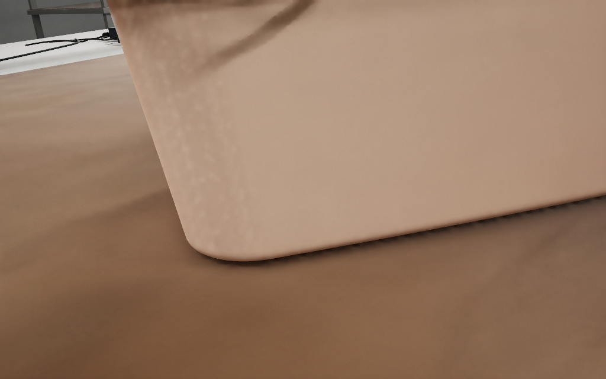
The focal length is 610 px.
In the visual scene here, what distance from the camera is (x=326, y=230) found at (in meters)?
0.31

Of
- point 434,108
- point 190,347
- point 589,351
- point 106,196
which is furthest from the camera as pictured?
point 106,196

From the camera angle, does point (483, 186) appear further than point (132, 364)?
Yes

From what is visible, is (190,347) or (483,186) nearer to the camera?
(190,347)

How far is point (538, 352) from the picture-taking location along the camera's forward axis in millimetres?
226

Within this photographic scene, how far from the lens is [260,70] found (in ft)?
0.88

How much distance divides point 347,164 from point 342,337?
0.09 metres

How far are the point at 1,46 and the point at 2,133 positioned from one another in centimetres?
122.5

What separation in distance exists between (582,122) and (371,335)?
168mm

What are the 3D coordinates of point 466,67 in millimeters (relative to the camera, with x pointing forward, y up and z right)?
(289, 57, 77)

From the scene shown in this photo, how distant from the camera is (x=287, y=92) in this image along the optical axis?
274mm

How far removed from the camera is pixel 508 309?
0.833 ft

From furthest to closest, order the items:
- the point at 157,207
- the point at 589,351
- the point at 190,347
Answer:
the point at 157,207, the point at 190,347, the point at 589,351

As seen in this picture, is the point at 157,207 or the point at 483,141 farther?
the point at 157,207

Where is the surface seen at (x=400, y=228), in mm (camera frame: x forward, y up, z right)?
(318, -20, 50)

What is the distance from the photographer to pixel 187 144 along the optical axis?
0.28 metres

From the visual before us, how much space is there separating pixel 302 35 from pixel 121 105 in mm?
528

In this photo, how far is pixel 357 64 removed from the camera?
0.904 ft

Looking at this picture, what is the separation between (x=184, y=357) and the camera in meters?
0.24

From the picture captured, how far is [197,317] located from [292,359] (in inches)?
2.19

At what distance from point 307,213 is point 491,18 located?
125mm

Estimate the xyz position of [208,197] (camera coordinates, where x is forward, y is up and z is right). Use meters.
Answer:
(0.294, -0.004, -0.045)

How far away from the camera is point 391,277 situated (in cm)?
28.8
